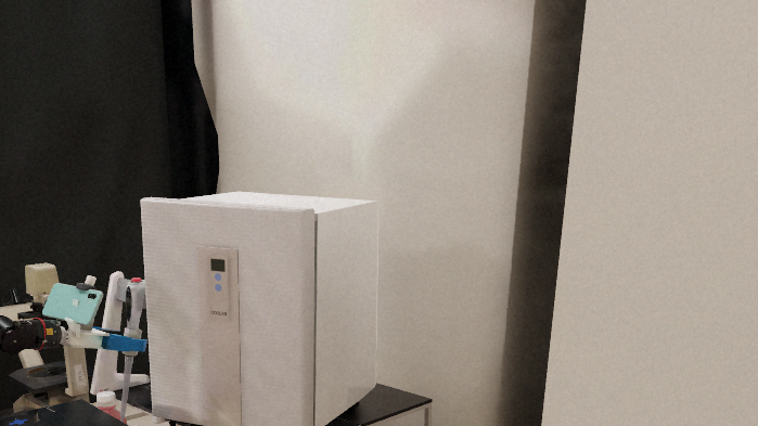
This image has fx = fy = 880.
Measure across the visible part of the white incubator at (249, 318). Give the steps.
Real size ≈ 48.7 cm
Opposite edges: (147, 318), (377, 318)
Size in the image = 377 - 147 = 230 px
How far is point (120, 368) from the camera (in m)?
2.65
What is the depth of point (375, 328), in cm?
194.7
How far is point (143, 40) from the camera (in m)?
2.48
